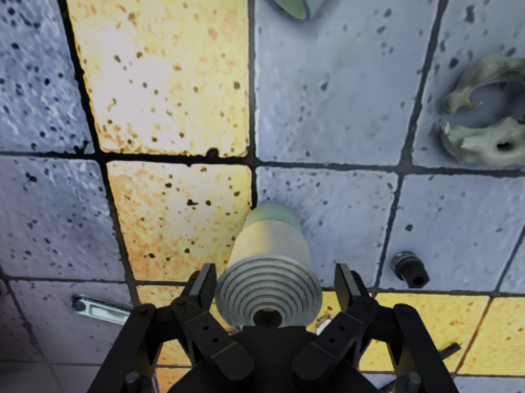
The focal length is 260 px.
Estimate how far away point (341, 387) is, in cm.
9.8
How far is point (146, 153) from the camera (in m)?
0.258
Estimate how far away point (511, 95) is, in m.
0.236
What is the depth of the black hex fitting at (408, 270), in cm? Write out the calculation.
Real size ≈ 3.2 cm
Opposite edges: (400, 280), (420, 259)
Apparent size = sqrt((420 - 400)^2 + (280 - 259)^2) = 29 px
Depth = focal length * real size / apparent size = 260 * 3.2 / 29 = 28.7 cm
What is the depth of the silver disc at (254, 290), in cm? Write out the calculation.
Real size ≈ 7.3 cm
Opposite edges: (214, 293), (320, 287)
Apparent size = sqrt((320 - 214)^2 + (293 - 287)^2) = 106 px
Depth = focal length * real size / apparent size = 260 * 7.3 / 106 = 17.9 cm
